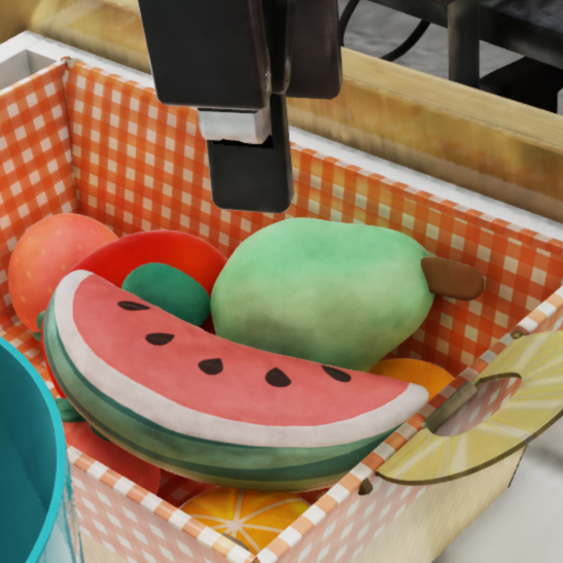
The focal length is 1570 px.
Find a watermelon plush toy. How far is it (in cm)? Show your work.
Pixel: (297, 414)
Edges: (194, 479), (241, 344)
Apparent size = √((241 - 194)² + (479 - 344)²) = 143 px
Real size ≈ 4.8 cm
Depth = focal length × real size / apparent size = 1570 × 4.8 / 143 = 52.7 cm
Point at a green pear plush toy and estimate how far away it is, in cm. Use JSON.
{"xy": [295, 312], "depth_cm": 53.4}
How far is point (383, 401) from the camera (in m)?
0.507
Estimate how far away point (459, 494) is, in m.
0.522
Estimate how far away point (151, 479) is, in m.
0.544
